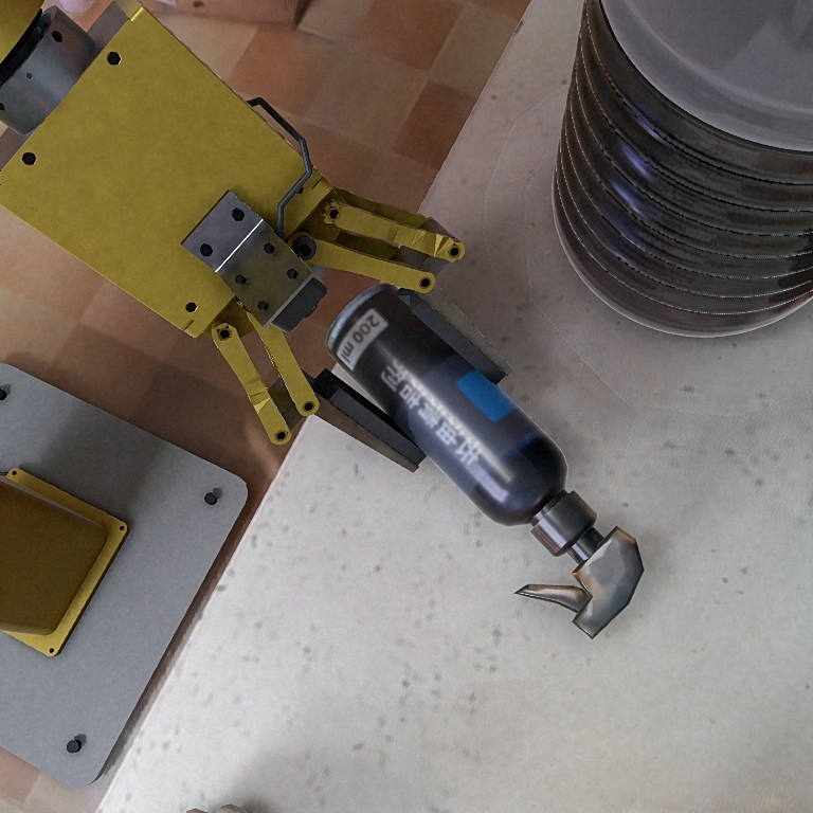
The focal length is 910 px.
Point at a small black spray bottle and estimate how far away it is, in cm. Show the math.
Pixel: (497, 452)
Edge pixels: (346, 306), (550, 509)
Span in pixels = √((550 - 346)² + (509 - 306)²) = 288 px
Real span ≈ 14.0 cm
Depth = focal length × real span / span in pixels = 910 × 14.0 / 288 = 44.2 cm
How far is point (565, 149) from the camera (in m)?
0.444
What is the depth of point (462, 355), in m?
0.432
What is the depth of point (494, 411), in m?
0.432
